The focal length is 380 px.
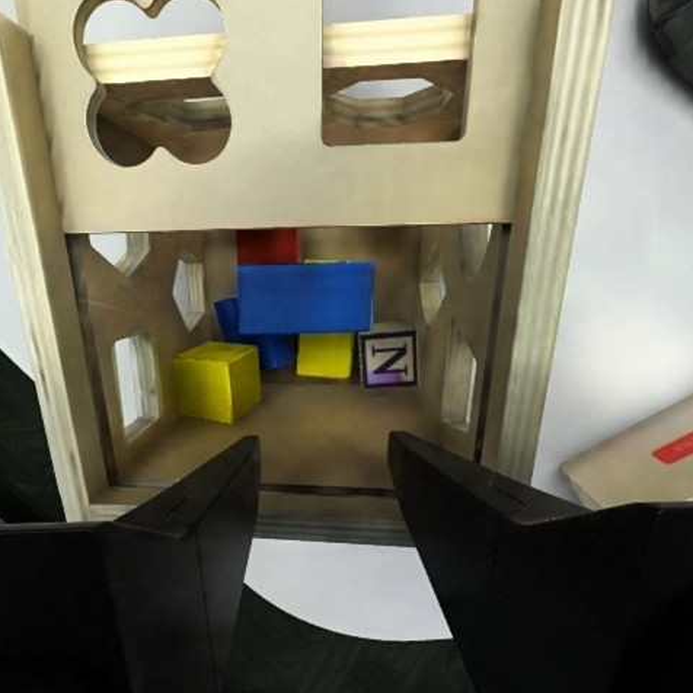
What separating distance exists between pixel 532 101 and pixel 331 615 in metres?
0.34

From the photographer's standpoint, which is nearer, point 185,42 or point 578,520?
point 578,520

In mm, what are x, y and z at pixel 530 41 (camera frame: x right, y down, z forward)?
(39, -67, 96)

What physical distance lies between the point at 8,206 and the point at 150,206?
0.03 metres

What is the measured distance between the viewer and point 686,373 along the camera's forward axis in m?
0.25

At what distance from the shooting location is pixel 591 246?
23.5 cm

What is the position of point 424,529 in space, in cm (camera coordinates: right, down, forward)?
(1.6, 4.1, 8.5)

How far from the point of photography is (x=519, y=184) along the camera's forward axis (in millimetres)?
101

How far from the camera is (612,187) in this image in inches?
9.02

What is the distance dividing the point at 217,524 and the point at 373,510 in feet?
0.20

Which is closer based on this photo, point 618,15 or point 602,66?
point 602,66

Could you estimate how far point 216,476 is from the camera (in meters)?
0.07

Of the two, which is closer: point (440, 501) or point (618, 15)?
point (440, 501)

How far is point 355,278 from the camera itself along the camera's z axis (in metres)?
0.17

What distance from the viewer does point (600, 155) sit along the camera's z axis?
0.740 feet

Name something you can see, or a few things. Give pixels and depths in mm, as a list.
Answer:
- blue rectangular block [325,306]: 164 mm
- yellow cube [213,374]: 164 mm

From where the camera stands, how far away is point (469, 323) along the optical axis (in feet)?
0.43

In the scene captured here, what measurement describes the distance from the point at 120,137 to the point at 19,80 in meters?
0.04
